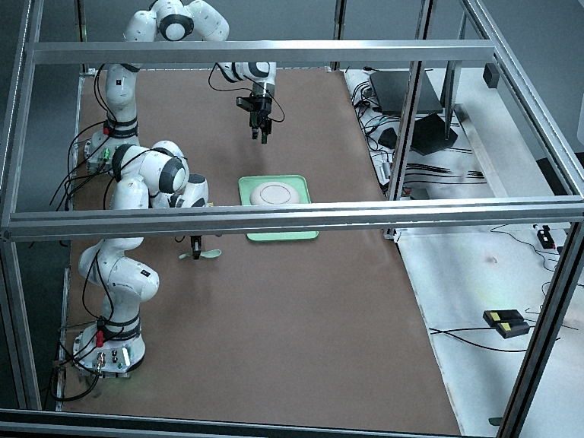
**Question:** dist the point at <55, 265> to the point at <60, 303>? Answer in meters.
**Answer:** 0.25m.

**Question:** Measure the straight-line distance from the point at <1, 147> to the point at <364, 55>. Answer in meters.
**Answer:** 0.91m.

**Question:** Of the point at <60, 303> and the point at <1, 147>, which one is farther from the camera?
**Answer:** The point at <60, 303>.

**Question:** Does the gap between the lens and the point at <55, 265> exceed 2m? (yes/no)
**Answer:** Yes.

**Question:** Between the point at <144, 145> and the point at <412, 363>, how far is it? Answer in meters.
**Answer:** 1.49m.

**Question:** Work out how far the point at <364, 55> is from the camera's viewpoint. Answer in meters.
**Answer:** 2.32m.

